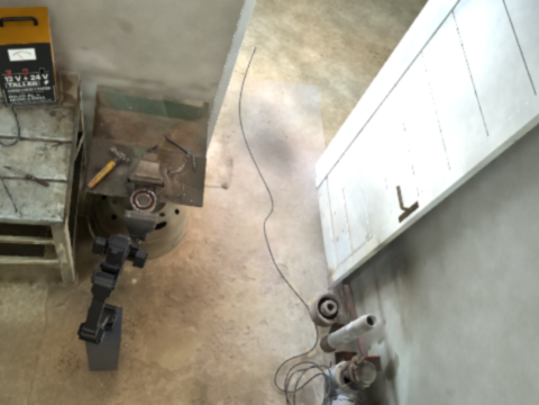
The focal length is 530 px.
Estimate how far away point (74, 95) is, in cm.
250.2
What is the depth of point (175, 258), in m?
3.18
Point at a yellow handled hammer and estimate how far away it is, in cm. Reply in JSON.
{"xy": [121, 158], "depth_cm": 232.3}
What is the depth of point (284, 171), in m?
3.66
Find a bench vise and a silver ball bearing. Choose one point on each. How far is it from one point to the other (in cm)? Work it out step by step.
Bench vise: at (146, 174), depth: about 216.1 cm
Silver ball bearing: at (146, 192), depth: about 216.3 cm
Difference in the image plane: about 7.3 cm
Depth difference = 216.3 - 216.1 = 0.2 cm
Distance = sqrt(difference in the image plane^2 + depth difference^2) = sqrt(7.3^2 + 0.2^2) = 7.3 cm
